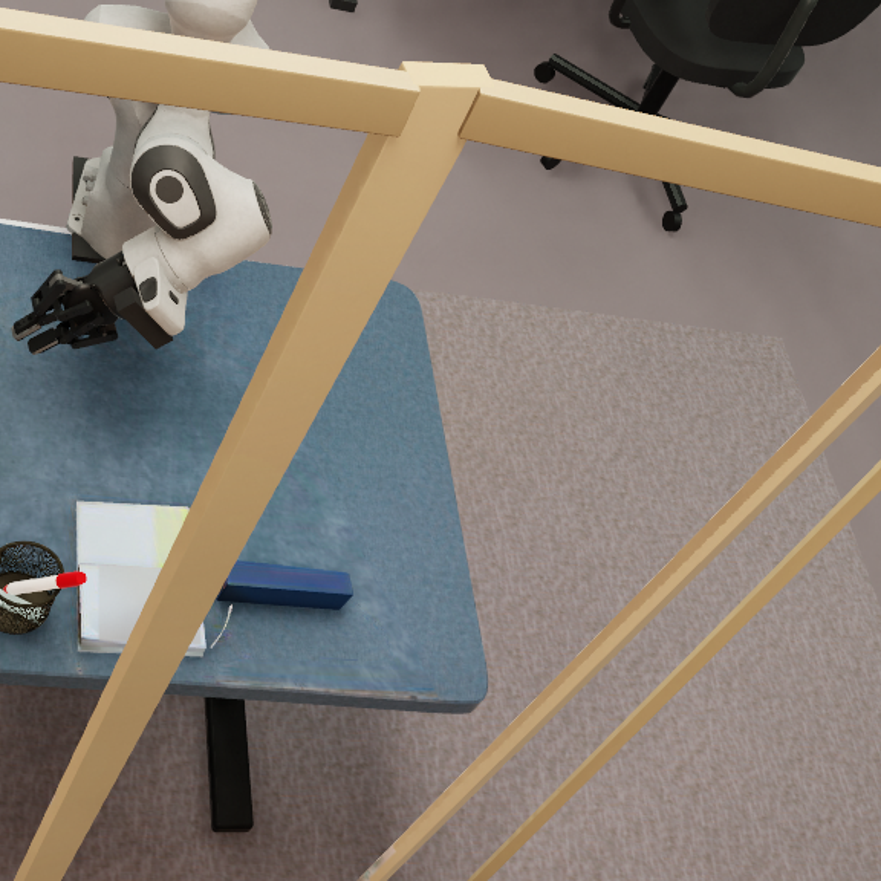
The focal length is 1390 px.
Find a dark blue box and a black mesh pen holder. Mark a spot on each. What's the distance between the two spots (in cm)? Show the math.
Dark blue box: at (306, 591), depth ≈ 173.5 cm
Black mesh pen holder: at (20, 623), depth ≈ 163.5 cm
Gap in the image plane ≈ 33.2 cm
Depth gap = 173.5 − 163.5 = 10.0 cm
Straight-line distance = √(gap in the image plane² + depth gap²) = √(33.2² + 10.0²) = 34.7 cm
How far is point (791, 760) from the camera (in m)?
2.842
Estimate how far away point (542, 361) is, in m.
3.277
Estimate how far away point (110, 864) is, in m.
2.262
